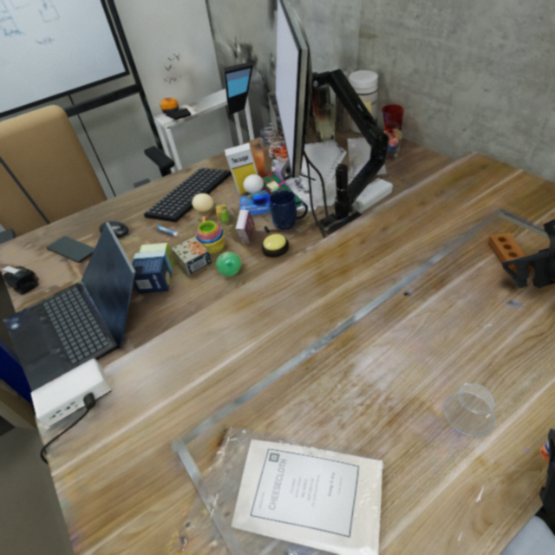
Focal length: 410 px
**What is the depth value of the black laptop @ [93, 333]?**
1.078 meters

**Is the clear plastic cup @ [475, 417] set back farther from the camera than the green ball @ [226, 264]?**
no

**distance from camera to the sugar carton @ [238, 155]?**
1.363 meters

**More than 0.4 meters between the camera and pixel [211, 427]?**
yes

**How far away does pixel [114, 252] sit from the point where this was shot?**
1.095 meters

